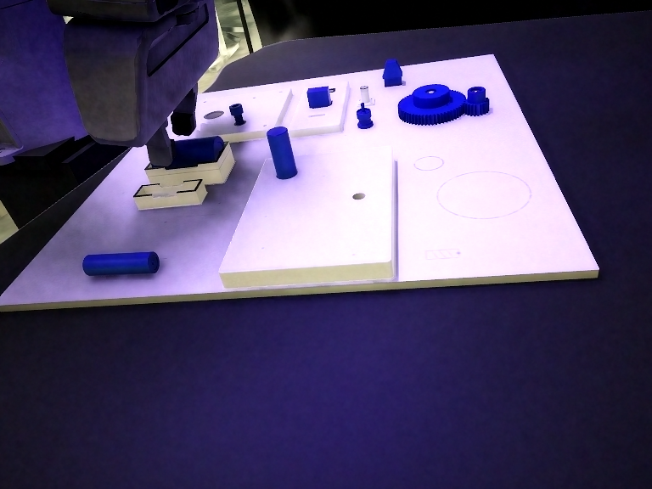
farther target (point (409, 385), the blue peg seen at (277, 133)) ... blue peg seen at (277, 133)
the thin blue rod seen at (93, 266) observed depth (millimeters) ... 351
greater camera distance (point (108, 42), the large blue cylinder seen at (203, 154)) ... large blue cylinder seen at (203, 154)
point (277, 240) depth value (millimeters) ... 334
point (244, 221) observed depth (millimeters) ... 360
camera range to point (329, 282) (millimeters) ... 312
